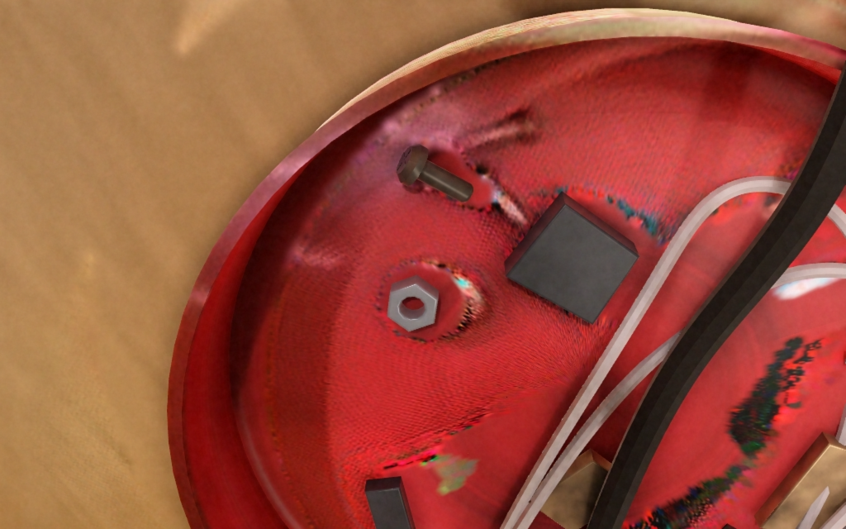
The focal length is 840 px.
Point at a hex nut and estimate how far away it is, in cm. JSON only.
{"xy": [430, 297], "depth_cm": 11.3}
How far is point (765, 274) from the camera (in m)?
0.094
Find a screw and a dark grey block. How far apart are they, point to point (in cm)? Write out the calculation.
Screw: pixel (410, 172), depth ≈ 10.4 cm
Dark grey block: pixel (570, 260), depth ≈ 10.7 cm
Difference in the image plane ≈ 2.3 cm
Depth difference = 10.7 − 10.4 = 0.3 cm
Distance = √(difference in the image plane² + depth difference²) = √(2.3² + 0.3²) = 2.3 cm
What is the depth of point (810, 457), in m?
0.121
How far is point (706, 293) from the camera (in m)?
0.113
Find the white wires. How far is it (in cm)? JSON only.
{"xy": [658, 277], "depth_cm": 11.0}
